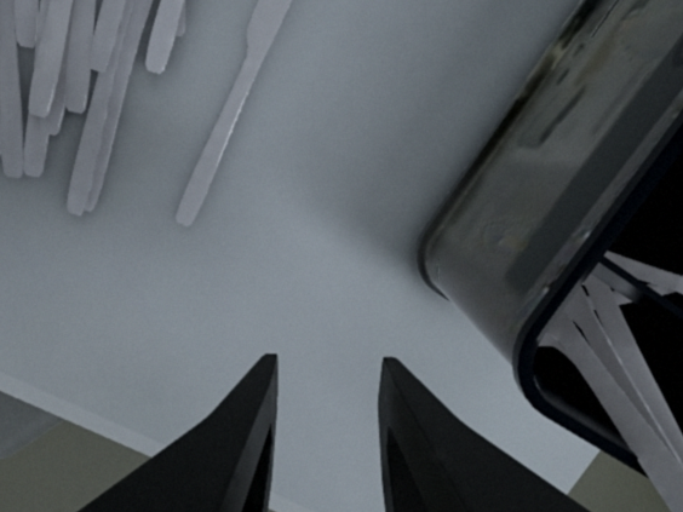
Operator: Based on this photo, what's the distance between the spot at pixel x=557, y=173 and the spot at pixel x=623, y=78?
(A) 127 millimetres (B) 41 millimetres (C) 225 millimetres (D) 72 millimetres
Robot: (B) 41 millimetres
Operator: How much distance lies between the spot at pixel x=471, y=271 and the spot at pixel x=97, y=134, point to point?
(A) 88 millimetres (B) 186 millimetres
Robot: (B) 186 millimetres
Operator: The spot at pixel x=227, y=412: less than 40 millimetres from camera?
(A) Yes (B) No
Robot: (B) No
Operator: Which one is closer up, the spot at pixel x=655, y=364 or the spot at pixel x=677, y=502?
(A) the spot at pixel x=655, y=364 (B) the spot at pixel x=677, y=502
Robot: (B) the spot at pixel x=677, y=502
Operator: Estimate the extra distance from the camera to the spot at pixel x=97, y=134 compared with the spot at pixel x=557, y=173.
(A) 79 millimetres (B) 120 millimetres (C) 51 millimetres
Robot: (C) 51 millimetres
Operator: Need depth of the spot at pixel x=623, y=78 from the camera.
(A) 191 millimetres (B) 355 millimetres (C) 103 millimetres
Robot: (A) 191 millimetres
